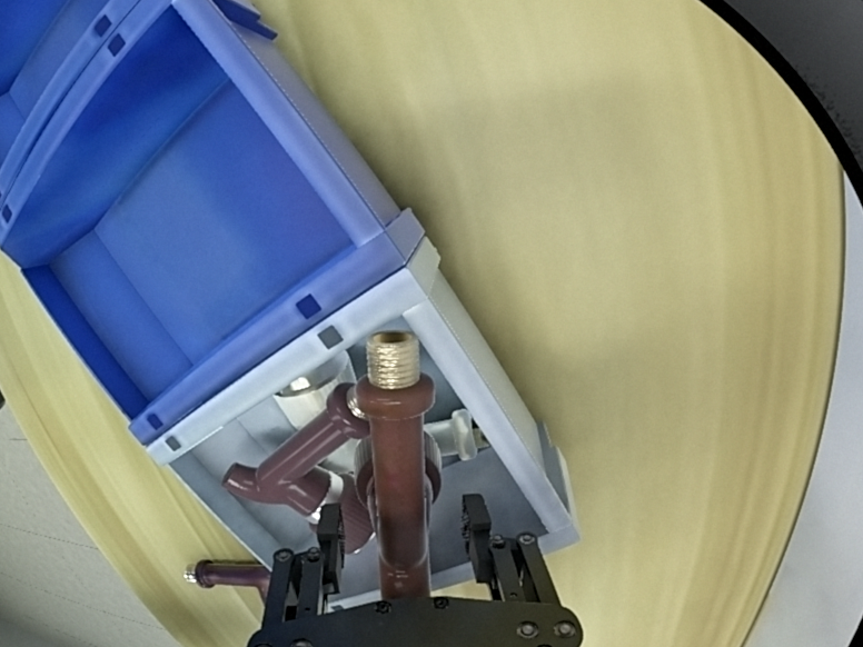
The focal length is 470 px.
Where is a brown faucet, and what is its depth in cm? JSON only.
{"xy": [407, 450], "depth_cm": 14.3}
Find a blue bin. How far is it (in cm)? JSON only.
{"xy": [176, 178], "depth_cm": 20.0}
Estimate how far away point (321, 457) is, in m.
0.198
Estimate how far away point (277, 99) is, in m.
0.111
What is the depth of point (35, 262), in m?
0.190
